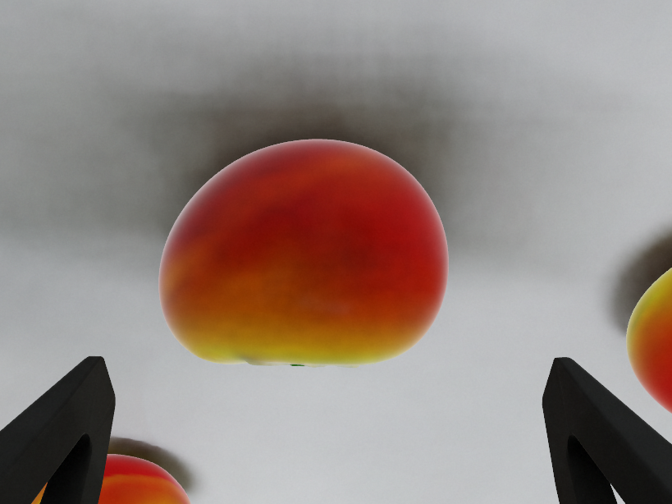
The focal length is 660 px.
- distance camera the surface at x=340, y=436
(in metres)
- 0.295 m
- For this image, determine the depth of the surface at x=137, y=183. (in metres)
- 0.196 m
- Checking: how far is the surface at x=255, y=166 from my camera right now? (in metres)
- 0.154 m
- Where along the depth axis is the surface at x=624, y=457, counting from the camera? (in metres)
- 0.102 m
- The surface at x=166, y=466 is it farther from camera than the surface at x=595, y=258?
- yes
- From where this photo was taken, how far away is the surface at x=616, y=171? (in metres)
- 0.197 m
